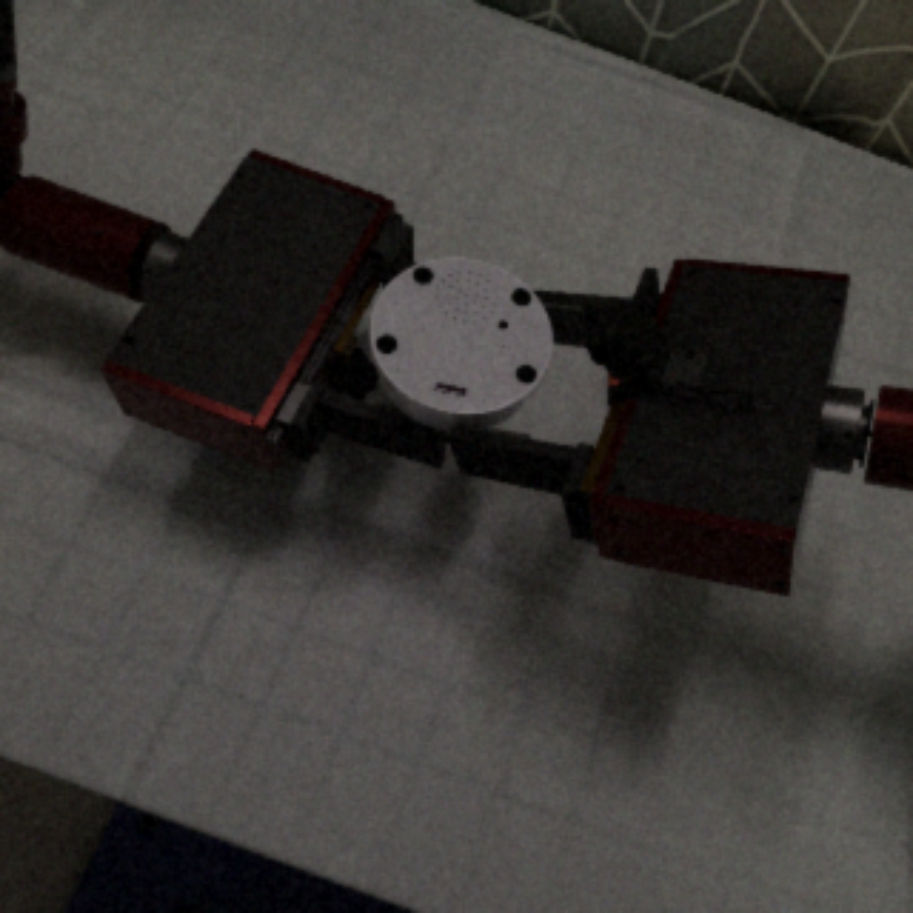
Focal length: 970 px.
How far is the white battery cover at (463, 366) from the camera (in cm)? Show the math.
Actual span ~ 4.9 cm
Opposite edges: (402, 354), (507, 376)
Span in the image = sqrt((507 - 402)**2 + (376 - 354)**2) = 107 px
Depth = focal length * actual span / span in the image = 970 * 4.9 / 107 = 44.4 cm
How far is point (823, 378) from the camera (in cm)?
41.6
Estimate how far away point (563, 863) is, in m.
0.49
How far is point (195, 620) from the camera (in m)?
0.51
